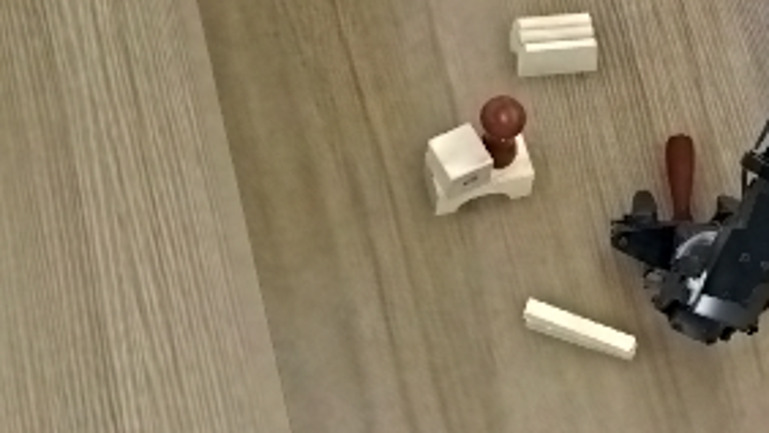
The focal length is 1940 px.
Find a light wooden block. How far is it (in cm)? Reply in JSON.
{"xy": [473, 167], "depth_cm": 116.9}
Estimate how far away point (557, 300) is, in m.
1.209
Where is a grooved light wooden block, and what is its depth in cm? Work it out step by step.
Position in the image: (579, 58)
Edge pixels: (510, 48), (596, 41)
Size in pixels = √((596 − 510)² + (48 − 41)²) = 86 px
Real size ≈ 5.8 cm
Depth = focal length × real size / size in pixels = 1940 × 5.8 / 86 = 130.8 cm
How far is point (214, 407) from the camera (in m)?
1.015
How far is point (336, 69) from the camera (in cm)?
124.6
